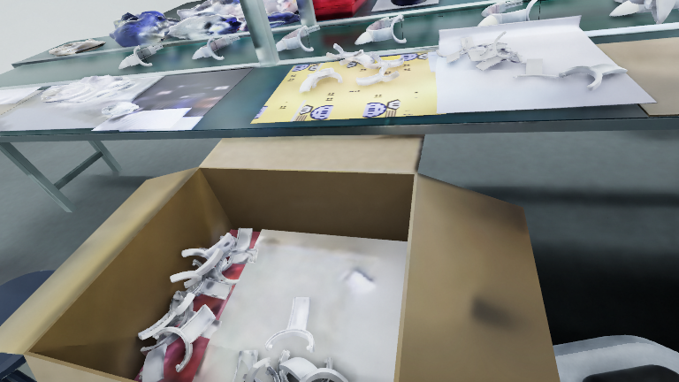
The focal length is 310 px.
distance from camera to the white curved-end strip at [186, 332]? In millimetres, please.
Close to 489 millimeters.
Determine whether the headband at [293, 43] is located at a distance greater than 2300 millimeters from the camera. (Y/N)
N.
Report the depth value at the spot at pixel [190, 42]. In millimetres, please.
Estimated at 1304 millimeters.
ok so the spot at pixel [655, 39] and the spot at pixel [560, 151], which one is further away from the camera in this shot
Looks like the spot at pixel [560, 151].
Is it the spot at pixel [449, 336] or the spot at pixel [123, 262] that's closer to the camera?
The spot at pixel [449, 336] sits closer.
